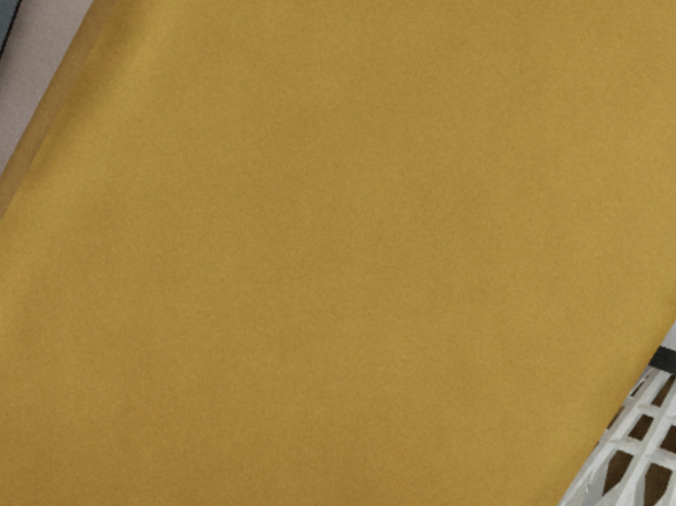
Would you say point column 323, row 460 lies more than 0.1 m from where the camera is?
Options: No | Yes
Yes
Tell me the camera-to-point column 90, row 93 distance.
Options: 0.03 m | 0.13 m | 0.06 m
0.13 m
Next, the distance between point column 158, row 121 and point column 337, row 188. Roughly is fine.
0.02 m.
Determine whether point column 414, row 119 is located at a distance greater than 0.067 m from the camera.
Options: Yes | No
Yes
